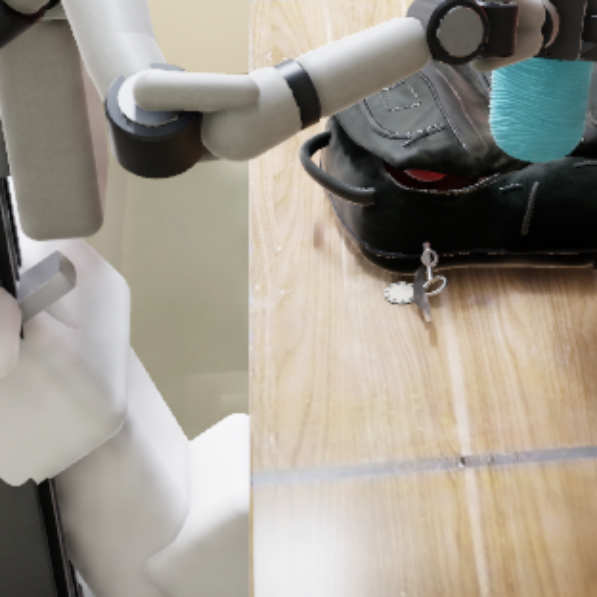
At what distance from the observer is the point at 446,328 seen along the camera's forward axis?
2198 mm

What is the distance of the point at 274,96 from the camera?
69.73 inches

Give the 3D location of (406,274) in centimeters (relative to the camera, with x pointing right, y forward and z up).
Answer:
(12.3, 227.3, 2.7)

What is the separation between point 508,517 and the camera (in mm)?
1945

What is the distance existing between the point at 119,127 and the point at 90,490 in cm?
91.3

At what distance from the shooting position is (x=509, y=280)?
2263 millimetres

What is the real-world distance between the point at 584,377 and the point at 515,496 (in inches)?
7.93

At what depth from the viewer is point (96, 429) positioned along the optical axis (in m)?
2.45

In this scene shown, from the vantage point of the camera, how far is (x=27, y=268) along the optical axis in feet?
7.88

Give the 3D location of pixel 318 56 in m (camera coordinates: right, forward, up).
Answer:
(0.018, 1.796, 0.218)

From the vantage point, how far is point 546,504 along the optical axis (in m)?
1.96

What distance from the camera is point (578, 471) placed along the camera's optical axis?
1.99 metres

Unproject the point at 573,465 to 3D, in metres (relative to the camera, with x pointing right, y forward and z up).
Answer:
(0.274, 1.999, -0.167)

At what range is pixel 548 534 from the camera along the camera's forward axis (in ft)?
6.30

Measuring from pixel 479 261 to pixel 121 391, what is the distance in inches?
19.49
